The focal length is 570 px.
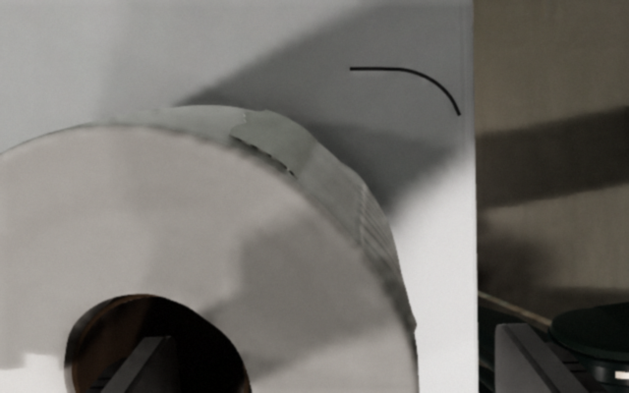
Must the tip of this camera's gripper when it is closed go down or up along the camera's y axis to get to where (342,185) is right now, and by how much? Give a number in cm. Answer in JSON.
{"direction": "up", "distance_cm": 4.6}

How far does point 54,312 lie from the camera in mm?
141

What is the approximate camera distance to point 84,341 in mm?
147

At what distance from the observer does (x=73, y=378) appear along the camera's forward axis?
0.147 metres

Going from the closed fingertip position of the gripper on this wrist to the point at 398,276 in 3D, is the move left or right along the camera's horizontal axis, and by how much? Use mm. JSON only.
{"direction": "right", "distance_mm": 19}

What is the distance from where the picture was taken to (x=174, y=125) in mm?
138

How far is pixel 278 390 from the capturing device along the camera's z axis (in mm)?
143

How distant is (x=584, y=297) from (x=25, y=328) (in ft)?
3.366

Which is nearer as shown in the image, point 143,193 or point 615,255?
point 143,193

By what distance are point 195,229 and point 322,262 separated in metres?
0.032

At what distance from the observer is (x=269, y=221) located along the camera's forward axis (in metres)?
0.136

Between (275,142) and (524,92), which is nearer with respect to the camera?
(275,142)

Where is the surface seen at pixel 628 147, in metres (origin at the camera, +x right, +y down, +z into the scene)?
(0.528, -0.082, 0.954)

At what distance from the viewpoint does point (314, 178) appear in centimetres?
15.2

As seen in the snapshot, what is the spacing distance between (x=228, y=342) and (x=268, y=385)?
8.1 centimetres

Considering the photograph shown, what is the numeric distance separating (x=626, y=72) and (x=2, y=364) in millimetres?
1018

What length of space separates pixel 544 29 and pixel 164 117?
91.9 cm

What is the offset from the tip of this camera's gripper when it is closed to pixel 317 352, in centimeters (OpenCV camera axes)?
(-0.5, -0.4, -0.8)

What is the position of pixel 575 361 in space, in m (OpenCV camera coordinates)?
(0.058, 0.037, 0.126)

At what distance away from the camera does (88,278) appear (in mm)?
139

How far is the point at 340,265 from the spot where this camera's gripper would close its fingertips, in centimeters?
2.9

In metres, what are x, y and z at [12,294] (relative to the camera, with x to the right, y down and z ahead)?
(-0.075, 0.024, 0.141)

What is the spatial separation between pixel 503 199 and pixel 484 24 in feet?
0.970

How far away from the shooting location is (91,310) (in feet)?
0.480

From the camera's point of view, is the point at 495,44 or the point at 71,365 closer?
the point at 71,365
